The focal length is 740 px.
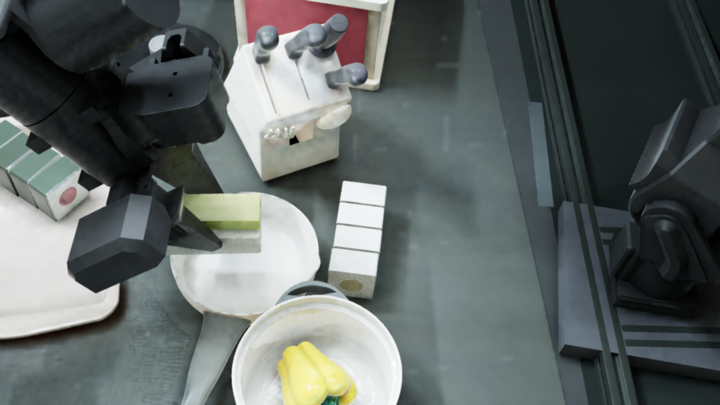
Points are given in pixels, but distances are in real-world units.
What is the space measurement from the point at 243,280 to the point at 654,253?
314 millimetres

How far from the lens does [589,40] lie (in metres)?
0.81

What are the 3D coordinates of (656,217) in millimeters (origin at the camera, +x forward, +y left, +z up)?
(497, -198, -10)

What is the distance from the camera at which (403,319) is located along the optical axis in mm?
596

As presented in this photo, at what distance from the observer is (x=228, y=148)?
2.259 feet

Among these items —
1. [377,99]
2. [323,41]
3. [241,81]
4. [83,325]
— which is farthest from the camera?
[377,99]

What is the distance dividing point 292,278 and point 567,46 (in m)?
0.41

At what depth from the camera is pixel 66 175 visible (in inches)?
23.92

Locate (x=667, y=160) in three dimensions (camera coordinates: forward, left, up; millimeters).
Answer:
(477, -197, 27)

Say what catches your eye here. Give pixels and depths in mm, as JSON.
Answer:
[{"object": "green block", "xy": [24, 170], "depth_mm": 607}, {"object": "grey handled knife", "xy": [316, 36], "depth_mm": 533}, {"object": "white block", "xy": [352, 193], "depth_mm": 620}]

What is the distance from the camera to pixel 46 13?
384mm

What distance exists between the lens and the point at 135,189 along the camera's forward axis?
1.562 ft

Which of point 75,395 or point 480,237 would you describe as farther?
point 480,237

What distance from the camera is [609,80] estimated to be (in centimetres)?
77.9

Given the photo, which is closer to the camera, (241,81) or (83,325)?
(83,325)

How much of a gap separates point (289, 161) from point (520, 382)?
0.883ft

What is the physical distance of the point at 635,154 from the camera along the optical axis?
0.72 metres

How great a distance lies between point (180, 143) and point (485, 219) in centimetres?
30.5
